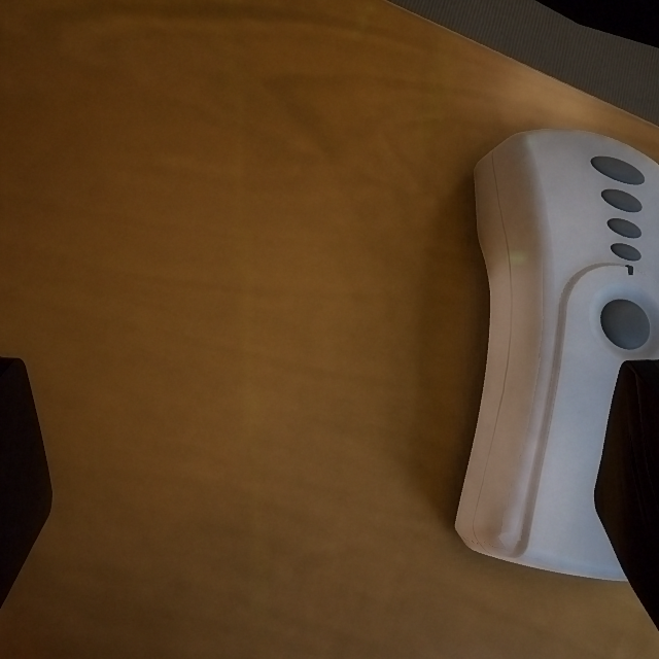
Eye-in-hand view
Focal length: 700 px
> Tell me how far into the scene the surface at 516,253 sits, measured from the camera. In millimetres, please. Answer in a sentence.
The distance from the camera to the surface at 516,253 comes out to 199mm.
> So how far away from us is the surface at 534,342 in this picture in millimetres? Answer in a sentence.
The depth of the surface at 534,342 is 185mm.
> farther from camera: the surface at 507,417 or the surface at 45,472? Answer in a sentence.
As for the surface at 507,417 and the surface at 45,472, the farther away is the surface at 507,417.
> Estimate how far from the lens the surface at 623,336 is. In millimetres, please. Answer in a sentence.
The distance between the lens and the surface at 623,336 is 186mm.
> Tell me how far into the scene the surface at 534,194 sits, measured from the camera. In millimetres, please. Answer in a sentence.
The surface at 534,194 lies at roughly 197mm from the camera.
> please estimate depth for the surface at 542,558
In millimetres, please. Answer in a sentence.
The surface at 542,558 appears at a camera distance of 177mm.
